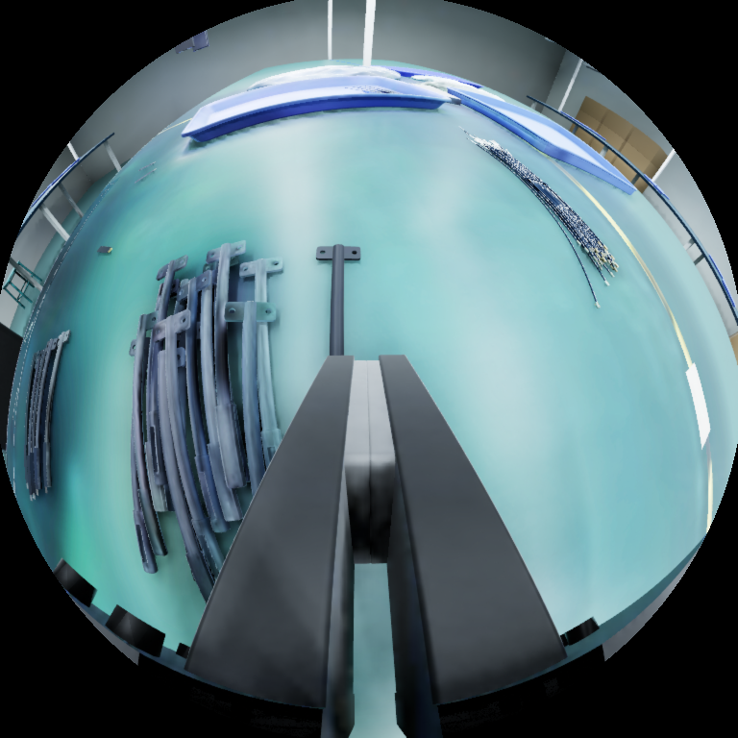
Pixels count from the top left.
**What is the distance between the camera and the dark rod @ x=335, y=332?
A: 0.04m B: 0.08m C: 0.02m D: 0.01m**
B

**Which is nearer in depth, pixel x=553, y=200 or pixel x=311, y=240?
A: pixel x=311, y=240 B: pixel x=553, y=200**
A

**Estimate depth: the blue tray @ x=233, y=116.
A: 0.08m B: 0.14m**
B

